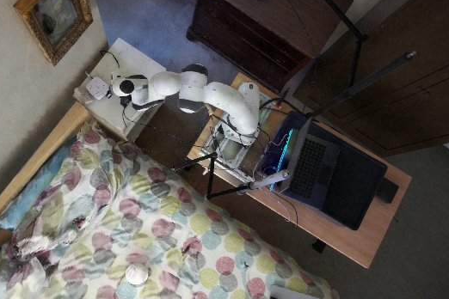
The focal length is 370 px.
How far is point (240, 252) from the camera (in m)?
2.310
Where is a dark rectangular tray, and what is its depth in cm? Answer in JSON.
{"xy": [347, 187], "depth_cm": 195.0}
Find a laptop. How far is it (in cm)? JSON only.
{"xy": [300, 149], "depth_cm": 169.8}
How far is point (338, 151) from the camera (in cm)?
195.2
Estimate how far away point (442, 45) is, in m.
1.712
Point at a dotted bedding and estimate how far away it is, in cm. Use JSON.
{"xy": [85, 168], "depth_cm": 211.8}
